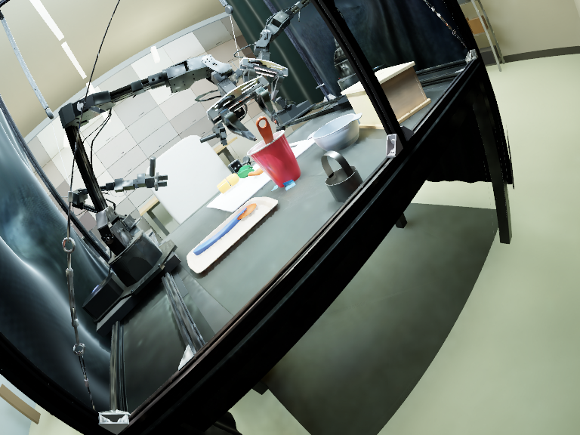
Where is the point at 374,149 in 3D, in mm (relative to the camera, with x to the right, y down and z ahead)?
(171, -139, 534)

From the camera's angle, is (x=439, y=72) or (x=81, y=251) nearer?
(x=81, y=251)

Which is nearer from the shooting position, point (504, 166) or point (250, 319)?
point (250, 319)

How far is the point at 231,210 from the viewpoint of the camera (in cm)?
71.1

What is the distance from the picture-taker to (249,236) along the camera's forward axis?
52.5 cm

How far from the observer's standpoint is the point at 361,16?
92.8cm

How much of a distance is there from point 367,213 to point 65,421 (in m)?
0.476

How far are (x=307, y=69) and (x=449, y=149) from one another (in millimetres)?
799

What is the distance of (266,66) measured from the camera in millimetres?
769

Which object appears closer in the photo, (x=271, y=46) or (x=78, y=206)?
(x=78, y=206)

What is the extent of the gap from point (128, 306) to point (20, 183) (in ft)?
1.609

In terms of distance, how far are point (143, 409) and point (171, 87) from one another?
2.059 ft

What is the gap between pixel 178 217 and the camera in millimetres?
1469

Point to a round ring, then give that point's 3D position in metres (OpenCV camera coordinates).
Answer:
(337, 186), at (0.072, -0.048, 0.416)

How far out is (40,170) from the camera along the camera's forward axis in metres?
0.658

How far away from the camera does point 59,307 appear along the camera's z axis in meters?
0.384

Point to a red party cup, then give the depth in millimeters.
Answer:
[279,168], 606 millimeters

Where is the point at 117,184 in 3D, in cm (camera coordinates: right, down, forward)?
(-69.5, -13.2, 96.6)

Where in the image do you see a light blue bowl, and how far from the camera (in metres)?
(349, 131), 0.597 metres

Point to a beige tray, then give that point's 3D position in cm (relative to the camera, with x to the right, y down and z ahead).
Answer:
[233, 236], at (-11.6, 3.8, 56.4)

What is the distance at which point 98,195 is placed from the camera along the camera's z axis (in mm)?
542
